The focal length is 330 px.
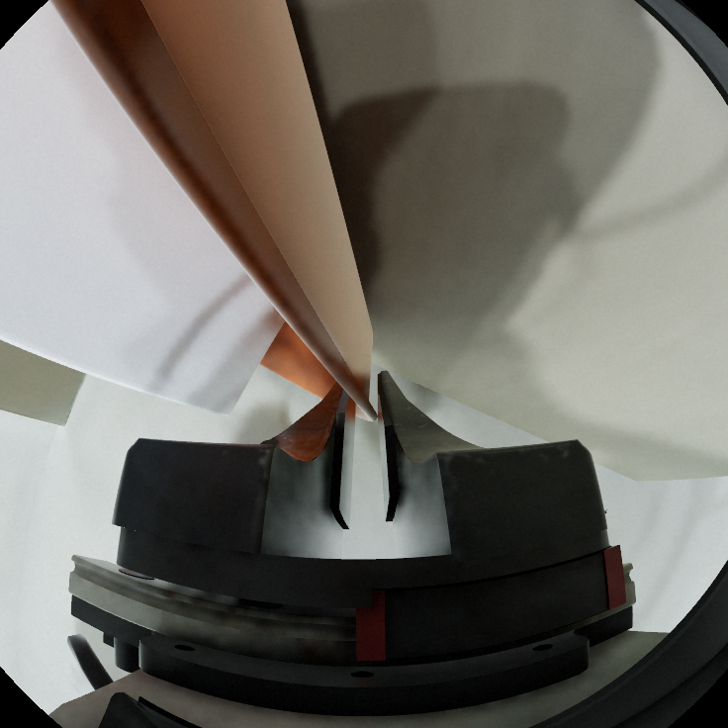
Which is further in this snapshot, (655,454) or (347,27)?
(655,454)

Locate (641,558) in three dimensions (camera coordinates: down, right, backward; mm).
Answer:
(160, 225, -166)

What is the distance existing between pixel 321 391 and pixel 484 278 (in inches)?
4.66

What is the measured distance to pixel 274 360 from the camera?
19.4 centimetres

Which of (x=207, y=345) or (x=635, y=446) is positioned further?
(x=635, y=446)

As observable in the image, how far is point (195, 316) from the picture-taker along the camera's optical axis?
0.299 ft

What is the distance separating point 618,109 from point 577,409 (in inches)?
5.41

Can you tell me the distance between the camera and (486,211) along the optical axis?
6.6cm

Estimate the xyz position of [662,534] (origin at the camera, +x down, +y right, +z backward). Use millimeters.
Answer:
(146, 251, -169)

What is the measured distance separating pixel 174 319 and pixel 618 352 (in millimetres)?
135

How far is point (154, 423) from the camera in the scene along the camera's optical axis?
8.59 inches

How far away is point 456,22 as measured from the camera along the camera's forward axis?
0.095 feet

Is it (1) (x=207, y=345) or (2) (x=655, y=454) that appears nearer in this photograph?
(1) (x=207, y=345)

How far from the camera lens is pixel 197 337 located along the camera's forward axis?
0.316 feet

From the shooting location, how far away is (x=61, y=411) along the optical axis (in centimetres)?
21.4

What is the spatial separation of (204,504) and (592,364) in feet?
0.388

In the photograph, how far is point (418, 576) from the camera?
26 millimetres
